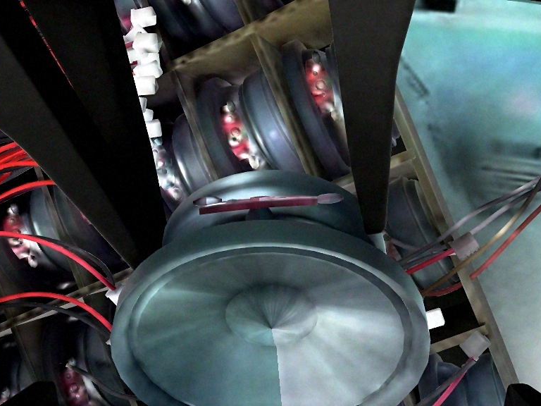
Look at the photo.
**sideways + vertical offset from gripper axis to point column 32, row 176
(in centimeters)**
left: 10.4 cm and down: 4.1 cm

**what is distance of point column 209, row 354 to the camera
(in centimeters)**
around 13.2 cm

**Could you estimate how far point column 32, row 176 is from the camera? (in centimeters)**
around 29.6 cm

